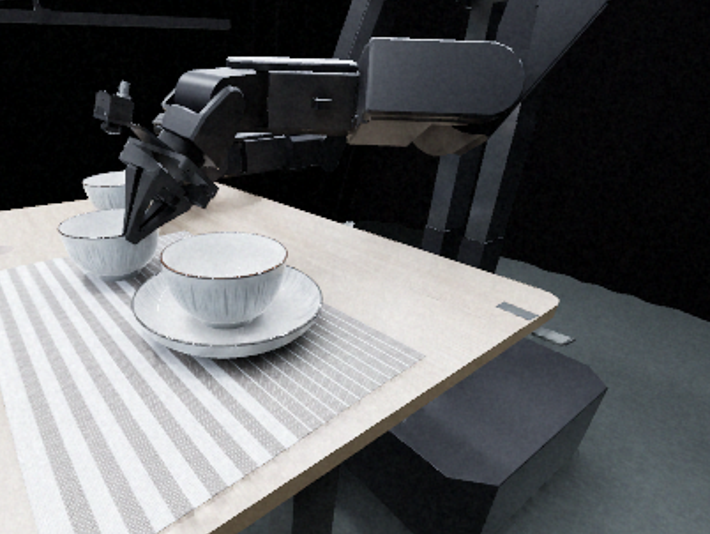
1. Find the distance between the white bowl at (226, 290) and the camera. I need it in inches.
11.7 inches
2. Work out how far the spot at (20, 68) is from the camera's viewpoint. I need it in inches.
46.9 inches
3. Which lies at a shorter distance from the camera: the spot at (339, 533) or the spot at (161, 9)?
The spot at (339, 533)
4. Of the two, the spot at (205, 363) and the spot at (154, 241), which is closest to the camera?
The spot at (205, 363)
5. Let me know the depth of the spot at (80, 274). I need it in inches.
16.4 inches
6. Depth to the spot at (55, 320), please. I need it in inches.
12.7 inches
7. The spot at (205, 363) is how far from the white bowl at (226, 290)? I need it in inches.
2.7 inches
